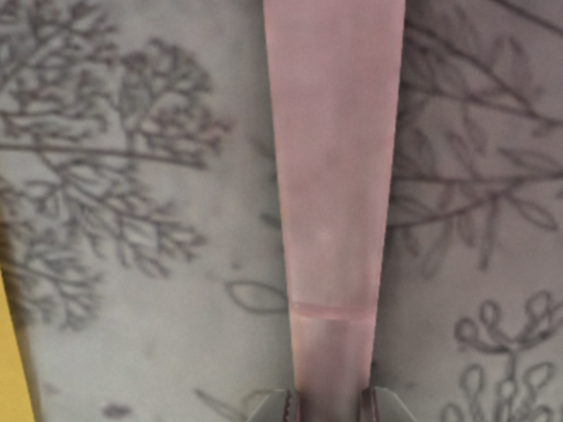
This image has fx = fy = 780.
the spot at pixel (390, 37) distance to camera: 86 millimetres
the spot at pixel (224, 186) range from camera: 104 millimetres
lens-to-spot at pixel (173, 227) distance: 106 millimetres
